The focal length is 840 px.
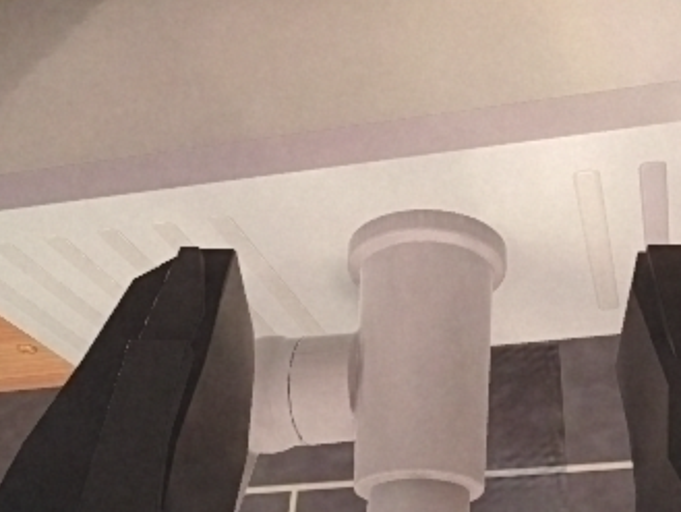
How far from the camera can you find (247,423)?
4.48 inches

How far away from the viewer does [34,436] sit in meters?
0.093

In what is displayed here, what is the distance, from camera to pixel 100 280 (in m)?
0.293

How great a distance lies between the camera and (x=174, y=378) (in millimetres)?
92

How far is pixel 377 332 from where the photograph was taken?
0.769ft

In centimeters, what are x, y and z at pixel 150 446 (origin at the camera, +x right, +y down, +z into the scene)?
(-1.8, 1.8, 8.8)

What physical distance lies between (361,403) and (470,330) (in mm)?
35

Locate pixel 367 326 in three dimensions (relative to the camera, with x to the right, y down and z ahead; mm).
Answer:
(8, 20, 240)

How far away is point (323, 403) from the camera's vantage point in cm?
23.5

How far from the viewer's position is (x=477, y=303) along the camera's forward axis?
0.237m

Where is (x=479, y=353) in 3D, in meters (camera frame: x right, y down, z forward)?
(0.039, 0.027, 0.232)

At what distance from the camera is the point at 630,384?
102mm

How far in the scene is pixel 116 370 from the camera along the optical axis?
0.319ft
